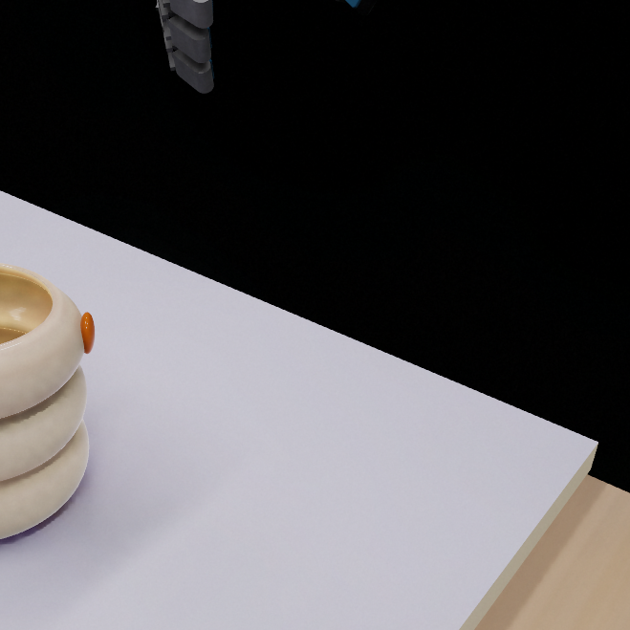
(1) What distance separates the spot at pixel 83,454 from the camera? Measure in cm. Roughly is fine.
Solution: 45
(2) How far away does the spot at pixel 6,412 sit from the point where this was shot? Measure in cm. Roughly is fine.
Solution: 39
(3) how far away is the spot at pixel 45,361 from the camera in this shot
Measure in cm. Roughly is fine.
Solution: 40
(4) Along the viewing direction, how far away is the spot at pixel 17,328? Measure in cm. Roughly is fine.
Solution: 46
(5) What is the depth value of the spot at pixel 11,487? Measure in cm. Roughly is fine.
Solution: 41
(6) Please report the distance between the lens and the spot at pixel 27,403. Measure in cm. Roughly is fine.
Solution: 39
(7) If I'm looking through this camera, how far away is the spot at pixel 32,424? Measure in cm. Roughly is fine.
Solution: 40
